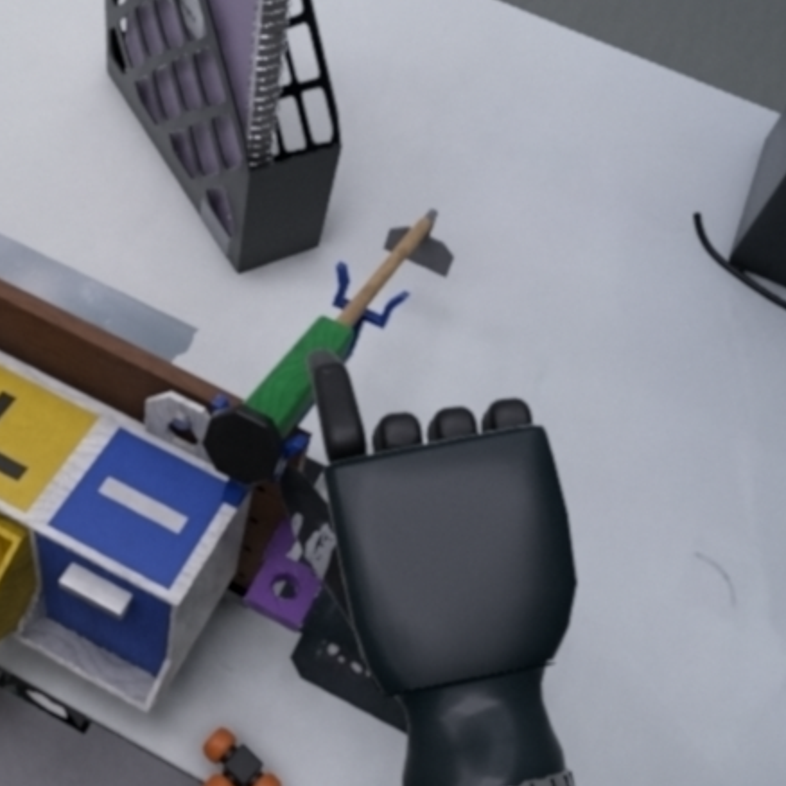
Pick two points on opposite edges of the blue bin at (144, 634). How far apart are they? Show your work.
True span: about 7.3 cm
Edges: (41, 573), (168, 643)
Apparent span = sqrt((168 - 41)^2 + (643 - 573)^2) = 145 px
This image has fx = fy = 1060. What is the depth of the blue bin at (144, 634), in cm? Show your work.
Depth = focal length * true span / apparent span = 1060 * 7.3 / 145 = 53.4 cm
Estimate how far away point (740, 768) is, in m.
0.61
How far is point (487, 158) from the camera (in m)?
0.91
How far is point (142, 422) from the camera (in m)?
0.54
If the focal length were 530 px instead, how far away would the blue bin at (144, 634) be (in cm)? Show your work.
Depth = focal length * true span / apparent span = 530 * 7.3 / 145 = 26.7 cm
